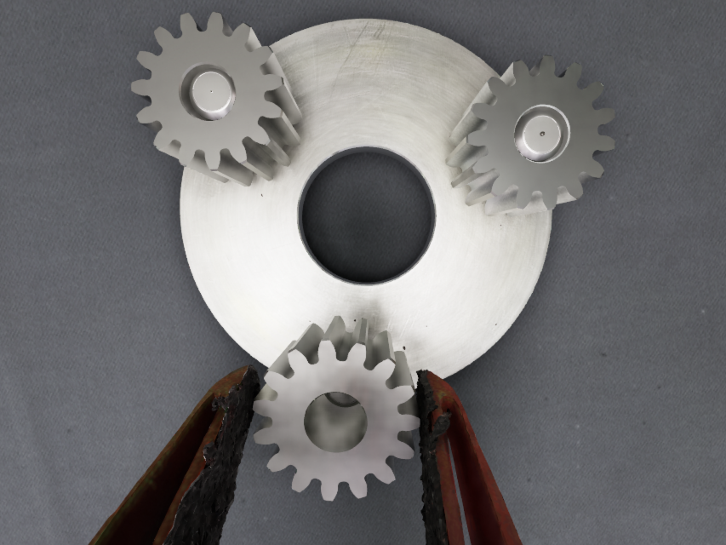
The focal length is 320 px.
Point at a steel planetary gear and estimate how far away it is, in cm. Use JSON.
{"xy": [366, 444], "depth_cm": 7.9}
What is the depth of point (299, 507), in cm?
13.6
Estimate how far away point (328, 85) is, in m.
0.113
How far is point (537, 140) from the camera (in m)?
0.090
